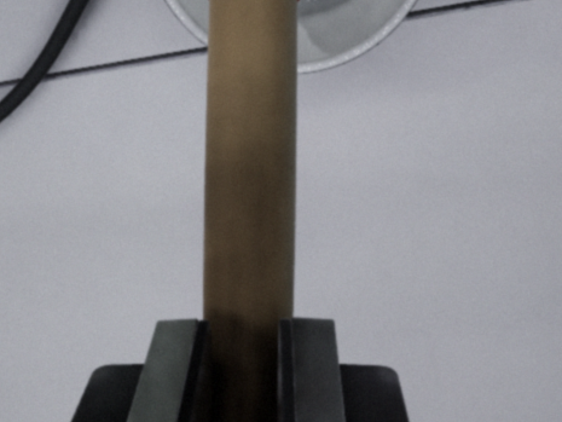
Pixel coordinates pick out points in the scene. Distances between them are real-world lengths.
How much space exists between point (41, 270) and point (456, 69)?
0.707ft

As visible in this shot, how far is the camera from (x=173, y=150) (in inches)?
12.76

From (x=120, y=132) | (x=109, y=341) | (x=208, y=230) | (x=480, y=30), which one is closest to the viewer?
(x=208, y=230)

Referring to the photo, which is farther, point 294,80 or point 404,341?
point 404,341

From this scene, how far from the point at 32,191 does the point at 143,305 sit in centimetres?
7.6

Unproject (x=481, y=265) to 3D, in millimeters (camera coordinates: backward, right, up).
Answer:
(-341, 95, -26)

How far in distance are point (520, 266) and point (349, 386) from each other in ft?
0.919

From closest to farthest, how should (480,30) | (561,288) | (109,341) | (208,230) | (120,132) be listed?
(208,230), (480,30), (120,132), (561,288), (109,341)

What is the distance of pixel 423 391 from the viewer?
14.63 inches

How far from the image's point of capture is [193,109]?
316mm

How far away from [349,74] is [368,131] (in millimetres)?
27

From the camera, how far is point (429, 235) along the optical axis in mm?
336

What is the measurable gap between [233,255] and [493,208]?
0.835 feet

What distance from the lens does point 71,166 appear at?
329 mm

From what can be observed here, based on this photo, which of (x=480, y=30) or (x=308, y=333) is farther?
(x=480, y=30)

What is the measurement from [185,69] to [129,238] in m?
0.087

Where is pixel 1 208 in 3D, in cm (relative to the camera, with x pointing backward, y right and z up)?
(-33.9, -13.1, 0.1)

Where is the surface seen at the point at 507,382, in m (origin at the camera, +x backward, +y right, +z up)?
(-0.367, 0.115, -0.087)

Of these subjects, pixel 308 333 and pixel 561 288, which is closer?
pixel 308 333

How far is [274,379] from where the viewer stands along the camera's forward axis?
3.61 inches

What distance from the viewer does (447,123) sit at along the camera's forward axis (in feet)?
1.029

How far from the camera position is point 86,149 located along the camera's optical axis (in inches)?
12.82

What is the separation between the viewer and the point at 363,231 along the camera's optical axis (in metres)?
0.336
